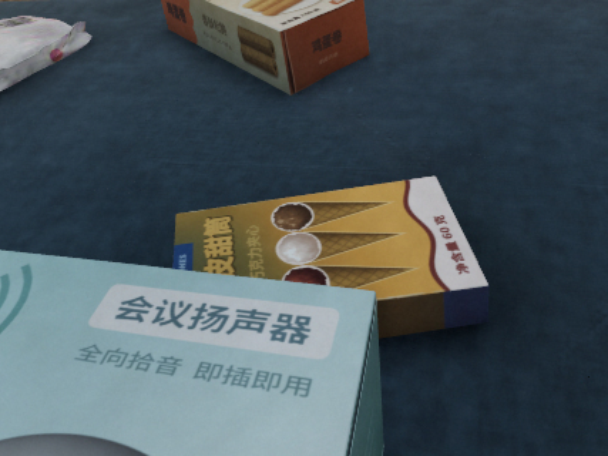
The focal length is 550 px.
> Could you estimate how far point x=160, y=398 is from the camera, in m?
0.15 metres
> Could you estimate how far point x=26, y=70 is from the camera, in m?
0.54 metres
> Could you estimate how far point x=88, y=439 is from the camera, in m?
0.14 metres
